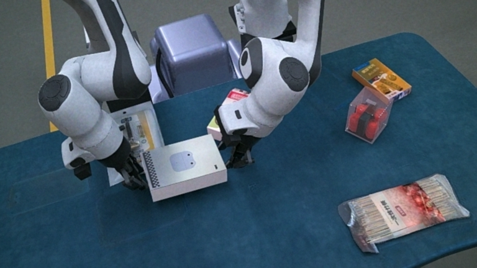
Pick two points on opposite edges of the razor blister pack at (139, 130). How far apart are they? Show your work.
Real size ≈ 6.7 cm
Edge pixels: (125, 135), (148, 128)
Apparent size = √((148 − 125)² + (135 − 128)²) = 24 px
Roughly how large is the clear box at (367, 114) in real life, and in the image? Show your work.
Real size ≈ 13.0 cm
Edge pixels: (358, 137), (378, 91)
Apparent size = √((378 − 358)² + (137 − 91)²) = 50 px
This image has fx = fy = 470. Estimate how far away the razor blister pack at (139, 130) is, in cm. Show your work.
Depth = focal length × real size / apparent size = 470 × 6.7 / 24 = 131.2 cm
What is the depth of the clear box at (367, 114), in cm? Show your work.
Depth = focal length × real size / apparent size = 470 × 13.0 / 50 = 122.2 cm
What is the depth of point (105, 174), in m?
1.22
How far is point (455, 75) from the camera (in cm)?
137.1
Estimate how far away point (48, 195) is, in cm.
119.3
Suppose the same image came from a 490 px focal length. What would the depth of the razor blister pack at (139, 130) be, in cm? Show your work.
Depth = focal length × real size / apparent size = 490 × 6.7 / 24 = 136.8 cm
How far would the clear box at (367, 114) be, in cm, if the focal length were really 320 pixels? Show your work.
Depth = focal length × real size / apparent size = 320 × 13.0 / 50 = 83.2 cm
